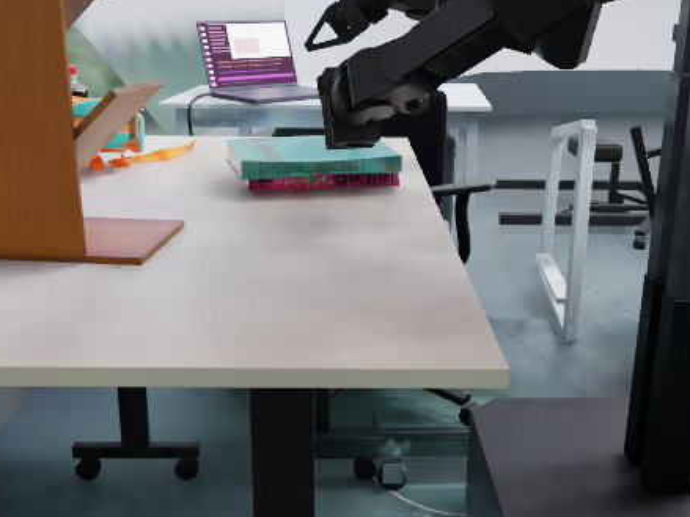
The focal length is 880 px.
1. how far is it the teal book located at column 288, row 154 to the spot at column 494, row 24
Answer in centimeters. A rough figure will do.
47
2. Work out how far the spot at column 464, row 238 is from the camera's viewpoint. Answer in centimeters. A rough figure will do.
198
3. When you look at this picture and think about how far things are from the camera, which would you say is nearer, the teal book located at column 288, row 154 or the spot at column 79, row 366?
spot at column 79, row 366
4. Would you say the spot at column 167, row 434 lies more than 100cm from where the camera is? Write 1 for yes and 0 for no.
1
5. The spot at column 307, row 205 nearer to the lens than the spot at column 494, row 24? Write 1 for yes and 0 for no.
0
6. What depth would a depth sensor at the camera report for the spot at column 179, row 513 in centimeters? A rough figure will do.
184
